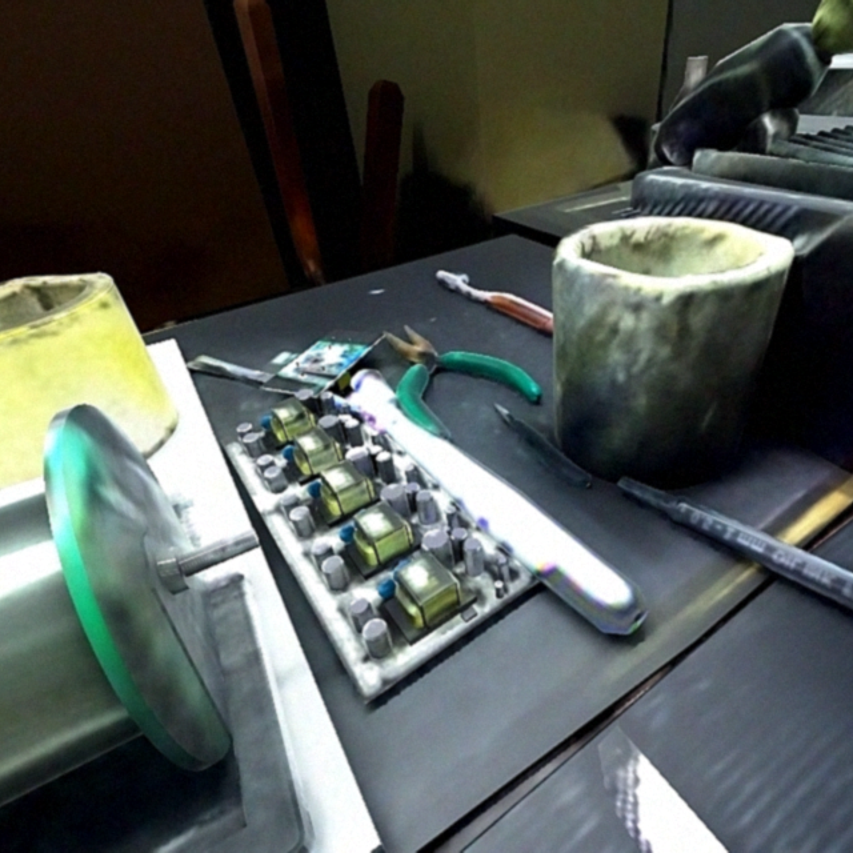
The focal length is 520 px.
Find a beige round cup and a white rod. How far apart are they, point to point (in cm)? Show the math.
Beige round cup: at (665, 368), depth ≈ 19.0 cm
White rod: at (537, 549), depth ≈ 18.7 cm
Offset in the image plane ≈ 8.1 cm
Depth offset = 19.0 - 18.7 = 0.3 cm
Distance = √(offset in the image plane² + depth offset²) = √(8.1² + 0.3²) = 8.1 cm
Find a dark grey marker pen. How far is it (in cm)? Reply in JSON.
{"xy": [831, 585], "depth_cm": 17.3}
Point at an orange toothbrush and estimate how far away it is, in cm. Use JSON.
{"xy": [531, 317], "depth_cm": 35.7}
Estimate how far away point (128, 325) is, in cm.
24.6
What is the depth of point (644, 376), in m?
0.19
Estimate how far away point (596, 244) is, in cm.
23.4
